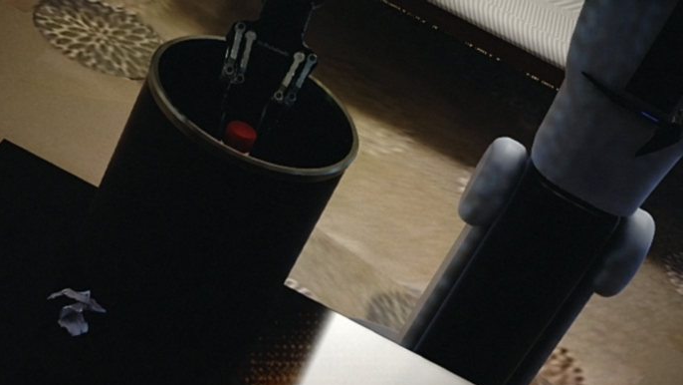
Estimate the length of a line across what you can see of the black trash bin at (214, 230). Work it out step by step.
True size ≈ 21.4 cm
Edge pixels: (113, 153), (308, 238)
Apparent size = sqrt((308 - 113)^2 + (238 - 153)^2) = 213 px
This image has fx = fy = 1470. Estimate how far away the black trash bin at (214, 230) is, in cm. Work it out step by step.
Distance from the camera = focal length * true size / apparent size = 1470 * 21.4 / 213 = 147.7 cm
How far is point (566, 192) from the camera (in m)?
2.13
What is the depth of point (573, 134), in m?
2.06
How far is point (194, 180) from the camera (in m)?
1.40
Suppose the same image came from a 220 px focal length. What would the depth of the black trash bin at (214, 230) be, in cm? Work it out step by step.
Distance from the camera = focal length * true size / apparent size = 220 * 21.4 / 213 = 22.1 cm
